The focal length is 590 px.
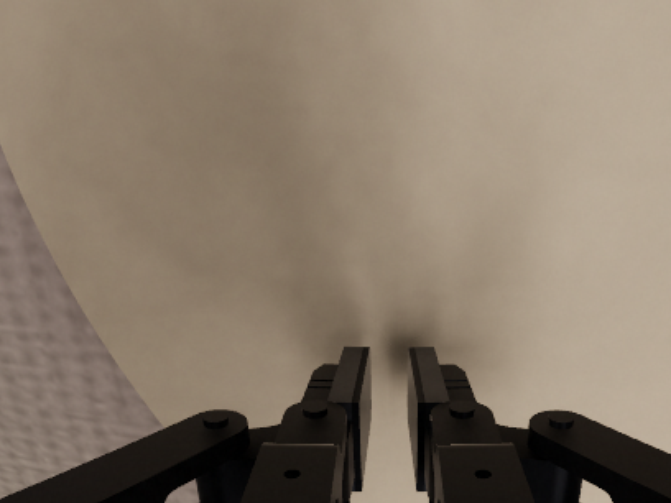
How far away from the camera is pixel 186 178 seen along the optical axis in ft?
0.49

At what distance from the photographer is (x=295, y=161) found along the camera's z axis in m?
0.14

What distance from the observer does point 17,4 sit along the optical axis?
134 millimetres

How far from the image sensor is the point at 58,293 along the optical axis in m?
0.17

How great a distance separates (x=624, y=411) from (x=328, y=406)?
0.11 metres

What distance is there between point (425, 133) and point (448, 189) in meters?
0.01

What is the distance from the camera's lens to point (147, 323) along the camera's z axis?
170 millimetres

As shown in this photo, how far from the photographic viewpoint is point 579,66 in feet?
0.41

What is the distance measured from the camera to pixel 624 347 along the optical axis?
0.518 ft

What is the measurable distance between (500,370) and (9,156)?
15.5 centimetres

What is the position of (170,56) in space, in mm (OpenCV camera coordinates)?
(-41, -47, 136)

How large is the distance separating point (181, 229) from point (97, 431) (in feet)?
0.30

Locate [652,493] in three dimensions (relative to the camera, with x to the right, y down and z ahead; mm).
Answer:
(47, 38, 76)

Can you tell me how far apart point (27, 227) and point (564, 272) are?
15.5cm

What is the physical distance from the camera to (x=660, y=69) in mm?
123

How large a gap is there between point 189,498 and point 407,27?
178 mm

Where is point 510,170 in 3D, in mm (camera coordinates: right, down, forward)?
(43, -20, 140)

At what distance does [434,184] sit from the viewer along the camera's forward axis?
0.14 m
